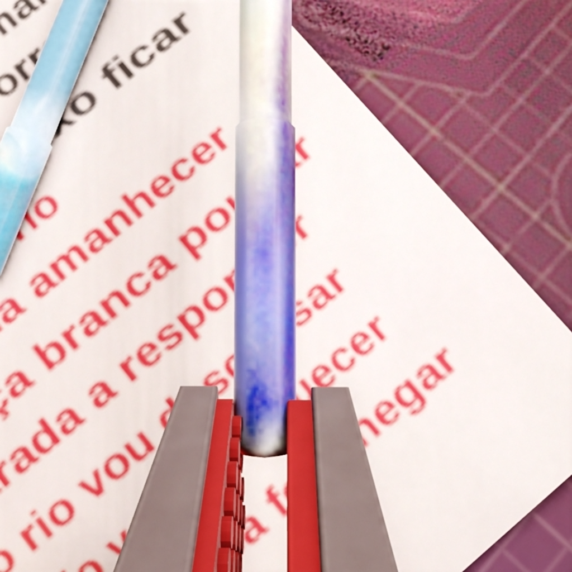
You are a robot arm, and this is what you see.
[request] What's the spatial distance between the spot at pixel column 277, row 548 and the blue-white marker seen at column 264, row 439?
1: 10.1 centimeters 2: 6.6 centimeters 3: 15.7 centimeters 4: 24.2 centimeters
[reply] 2
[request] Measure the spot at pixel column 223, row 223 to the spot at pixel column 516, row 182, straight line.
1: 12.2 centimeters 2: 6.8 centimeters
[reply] 2
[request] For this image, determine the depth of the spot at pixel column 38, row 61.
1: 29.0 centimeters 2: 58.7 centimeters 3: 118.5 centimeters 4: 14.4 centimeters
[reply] 4
